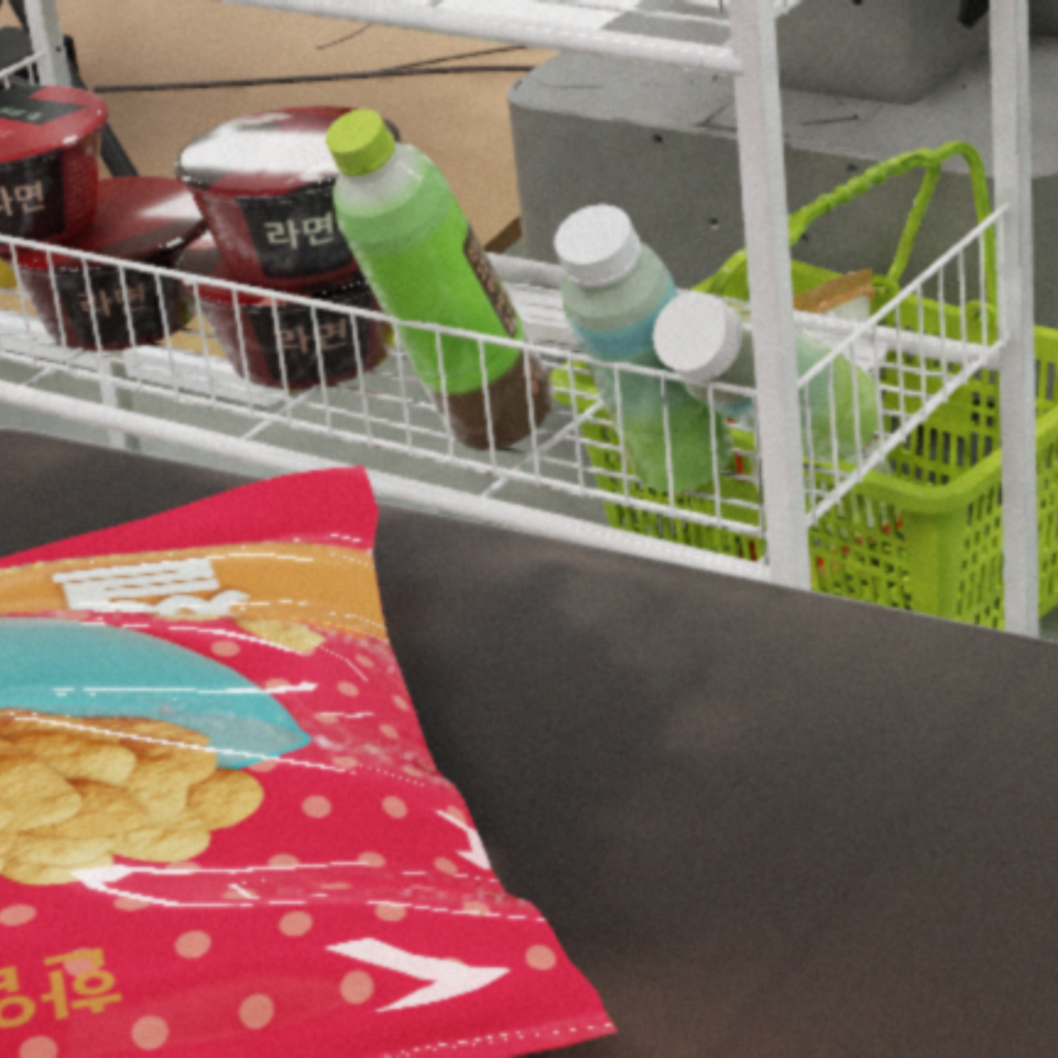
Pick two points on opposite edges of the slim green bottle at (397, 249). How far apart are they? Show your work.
True size ≈ 5.9 cm
Edge pixels: (361, 269), (465, 213)
Apparent size = √((465 - 361)² + (269 - 213)²) = 118 px
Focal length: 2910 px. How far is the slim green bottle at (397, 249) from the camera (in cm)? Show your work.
Depth = focal length × true size / apparent size = 2910 × 5.9 / 118 = 145.5 cm
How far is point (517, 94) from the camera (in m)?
2.361
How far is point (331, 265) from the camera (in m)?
1.592
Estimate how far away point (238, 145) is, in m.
1.609
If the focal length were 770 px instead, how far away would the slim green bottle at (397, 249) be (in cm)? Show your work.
Depth = focal length × true size / apparent size = 770 × 5.9 / 118 = 38.5 cm
